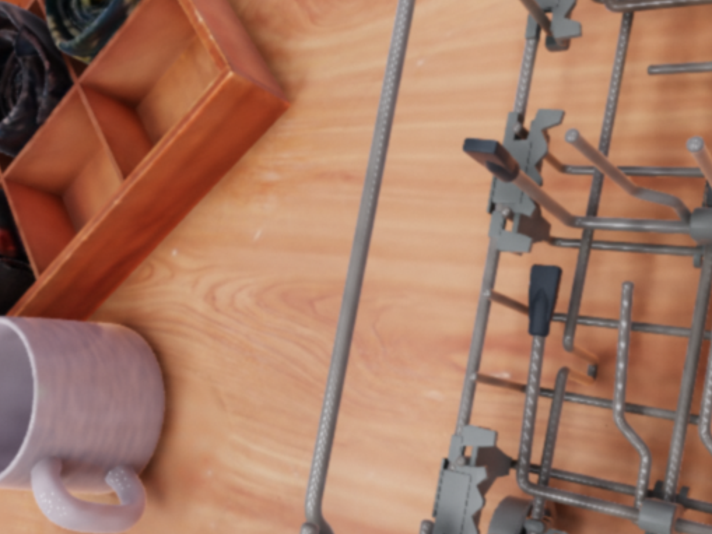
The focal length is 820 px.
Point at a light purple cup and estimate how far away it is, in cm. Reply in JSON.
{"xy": [104, 390], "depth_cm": 44.3}
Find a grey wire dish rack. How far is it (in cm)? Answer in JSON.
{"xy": [455, 510], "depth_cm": 27.7}
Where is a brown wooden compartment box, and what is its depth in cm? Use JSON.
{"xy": [153, 76], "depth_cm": 50.3}
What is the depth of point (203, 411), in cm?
46.3
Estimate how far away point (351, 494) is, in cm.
40.1
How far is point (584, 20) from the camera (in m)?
0.361
